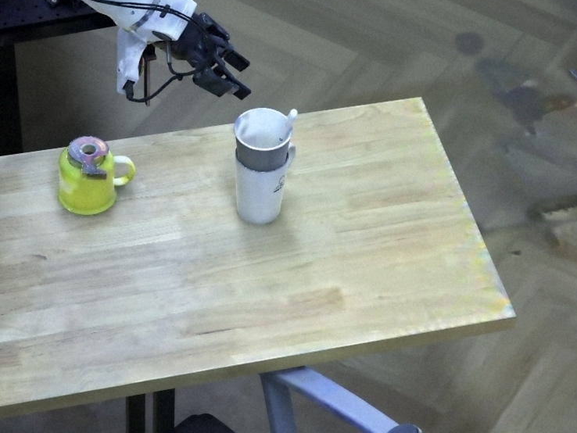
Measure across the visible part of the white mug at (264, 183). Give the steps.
True span ≈ 7.6 cm
Edge pixels: (236, 183), (284, 183)
Span in the image = 284 - 236 = 48 px
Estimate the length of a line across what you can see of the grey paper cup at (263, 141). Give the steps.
True span ≈ 10.2 cm
Edge pixels: (263, 107), (263, 171)
Span in the image = 171 - 107 = 64 px
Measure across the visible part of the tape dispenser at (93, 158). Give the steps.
True span ≈ 6.6 cm
Edge pixels: (67, 158), (109, 158)
Span in the image = 109 - 67 = 42 px
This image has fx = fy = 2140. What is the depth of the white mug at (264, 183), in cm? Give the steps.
Depth = focal length · true span / span in the image = 2140 · 7.6 / 48 = 338.8 cm
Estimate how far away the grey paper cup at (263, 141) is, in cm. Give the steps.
Depth = focal length · true span / span in the image = 2140 · 10.2 / 64 = 341.1 cm
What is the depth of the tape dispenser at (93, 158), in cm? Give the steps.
Depth = focal length · true span / span in the image = 2140 · 6.6 / 42 = 336.3 cm
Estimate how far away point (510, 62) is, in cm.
477.4
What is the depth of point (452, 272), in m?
3.40
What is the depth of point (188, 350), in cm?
323.6
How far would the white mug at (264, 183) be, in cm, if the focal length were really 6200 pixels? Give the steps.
Depth = focal length · true span / span in the image = 6200 · 7.6 / 48 = 981.7 cm
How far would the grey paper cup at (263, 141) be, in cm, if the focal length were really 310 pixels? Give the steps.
Depth = focal length · true span / span in the image = 310 · 10.2 / 64 = 49.4 cm
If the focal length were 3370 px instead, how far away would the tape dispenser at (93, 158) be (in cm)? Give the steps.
Depth = focal length · true span / span in the image = 3370 · 6.6 / 42 = 529.6 cm
